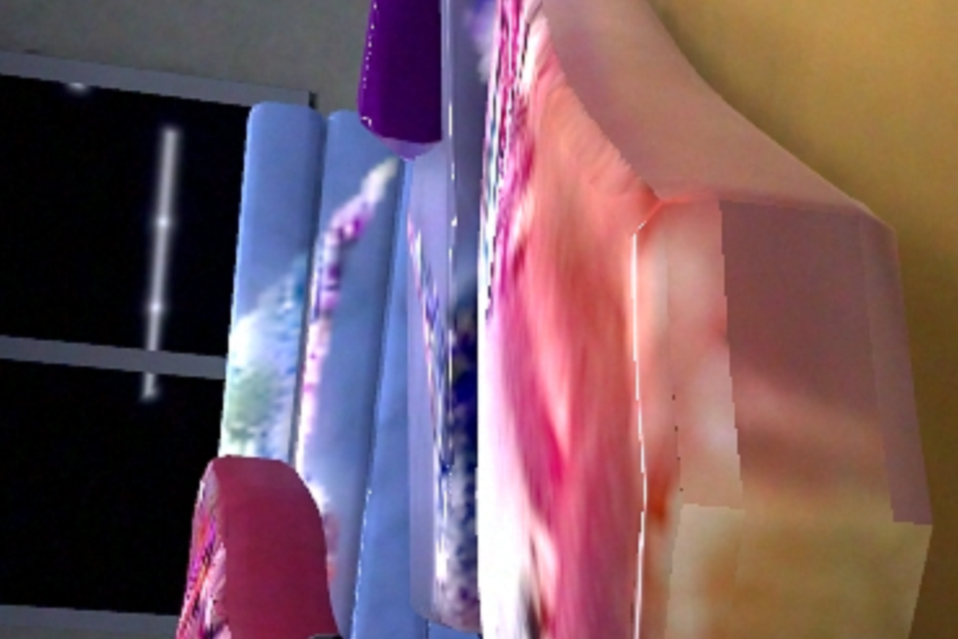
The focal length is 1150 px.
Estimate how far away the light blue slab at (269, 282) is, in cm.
82.8
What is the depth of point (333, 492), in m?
0.879
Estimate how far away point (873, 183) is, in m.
0.111
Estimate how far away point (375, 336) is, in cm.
86.3
